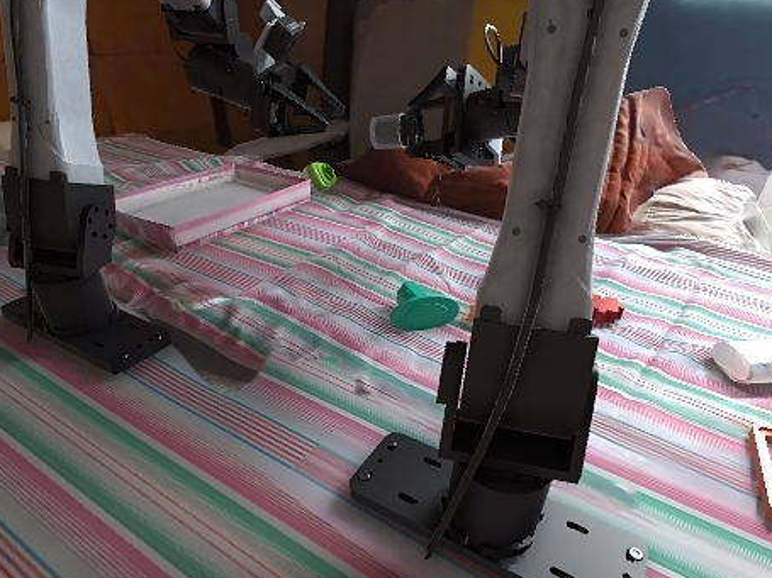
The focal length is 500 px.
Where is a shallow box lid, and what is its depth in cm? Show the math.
Location: (206, 202)
Edges: (122, 231), (306, 179)
Apparent size = sqrt((306 - 122)**2 + (231 - 179)**2) = 191 px
Actual size ~ 32.5 cm
Distance = focal length * actual size / apparent size = 500 * 32.5 / 191 = 85.1 cm
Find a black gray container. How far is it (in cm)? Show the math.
Location: (380, 134)
Edges: (369, 138), (423, 122)
Apparent size = sqrt((423 - 369)**2 + (138 - 122)**2) = 56 px
Actual size ~ 7.9 cm
Distance = focal length * actual size / apparent size = 500 * 7.9 / 56 = 70.5 cm
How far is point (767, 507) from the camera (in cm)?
36.8
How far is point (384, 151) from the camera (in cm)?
90.2
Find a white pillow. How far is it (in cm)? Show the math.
Location: (706, 200)
Edges: (649, 199), (766, 224)
Apparent size = sqrt((766 - 649)**2 + (224 - 199)**2) = 120 px
Actual size ~ 21.6 cm
Distance = focal length * actual size / apparent size = 500 * 21.6 / 120 = 90.0 cm
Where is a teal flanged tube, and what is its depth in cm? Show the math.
Location: (409, 316)
Edges: (397, 301), (448, 323)
Apparent size = sqrt((448 - 397)**2 + (323 - 301)**2) = 56 px
Actual size ~ 6.5 cm
Distance = focal length * actual size / apparent size = 500 * 6.5 / 56 = 58.0 cm
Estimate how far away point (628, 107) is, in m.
0.912
